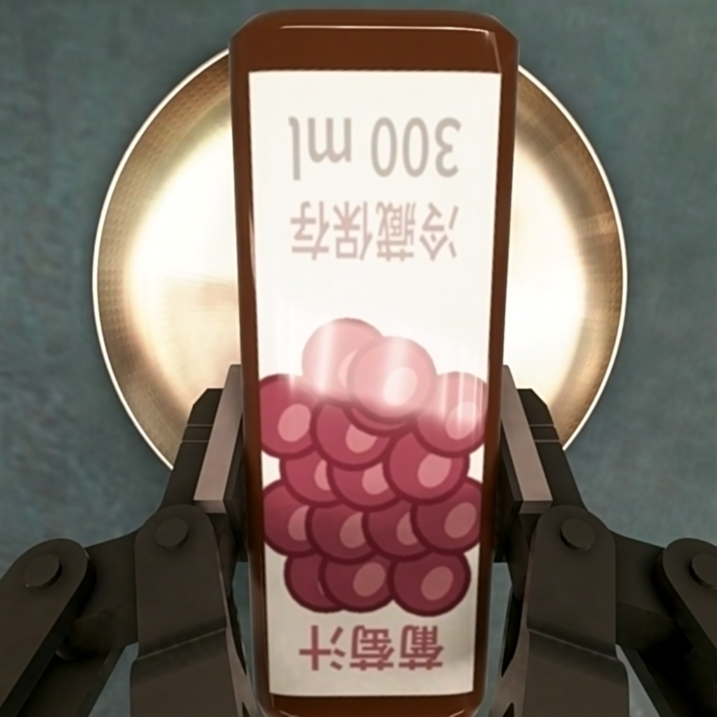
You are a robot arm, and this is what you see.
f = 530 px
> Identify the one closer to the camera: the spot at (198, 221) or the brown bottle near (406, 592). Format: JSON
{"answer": "brown bottle near (406, 592)"}
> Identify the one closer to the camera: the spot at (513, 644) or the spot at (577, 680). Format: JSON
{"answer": "spot at (577, 680)"}
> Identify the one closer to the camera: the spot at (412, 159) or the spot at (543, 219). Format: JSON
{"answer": "spot at (412, 159)"}
